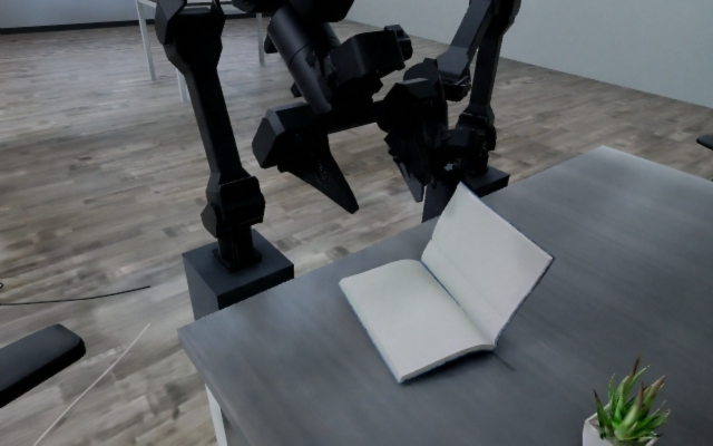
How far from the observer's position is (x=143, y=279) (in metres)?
1.93

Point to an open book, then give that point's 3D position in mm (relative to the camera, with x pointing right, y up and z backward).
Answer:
[451, 312], at (137, -129, -672)

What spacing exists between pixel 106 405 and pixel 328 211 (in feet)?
4.45

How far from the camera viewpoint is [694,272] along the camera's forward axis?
0.82 meters

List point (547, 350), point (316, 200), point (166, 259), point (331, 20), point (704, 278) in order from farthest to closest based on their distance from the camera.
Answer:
1. point (316, 200)
2. point (166, 259)
3. point (704, 278)
4. point (547, 350)
5. point (331, 20)

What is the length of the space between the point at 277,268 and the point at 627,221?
0.72 m

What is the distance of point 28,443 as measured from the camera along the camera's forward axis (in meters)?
1.30

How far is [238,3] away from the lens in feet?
1.54

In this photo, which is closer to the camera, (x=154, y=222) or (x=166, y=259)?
(x=166, y=259)

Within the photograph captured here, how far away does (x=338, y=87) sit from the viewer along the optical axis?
1.326 ft

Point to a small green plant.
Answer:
[628,425]

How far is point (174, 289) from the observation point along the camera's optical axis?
1.88m

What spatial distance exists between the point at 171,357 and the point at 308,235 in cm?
87.2

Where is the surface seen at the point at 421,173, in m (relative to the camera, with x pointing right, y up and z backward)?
(0.063, 0.048, -0.448)

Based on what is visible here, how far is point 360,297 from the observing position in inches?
28.04

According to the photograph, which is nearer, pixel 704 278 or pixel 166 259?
pixel 704 278

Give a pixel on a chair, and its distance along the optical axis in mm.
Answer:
[44,364], 604 mm

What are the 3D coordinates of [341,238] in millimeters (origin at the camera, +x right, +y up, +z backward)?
(-73, -73, -2250)

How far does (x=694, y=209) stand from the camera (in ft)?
3.35

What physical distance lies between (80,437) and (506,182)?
136.4cm
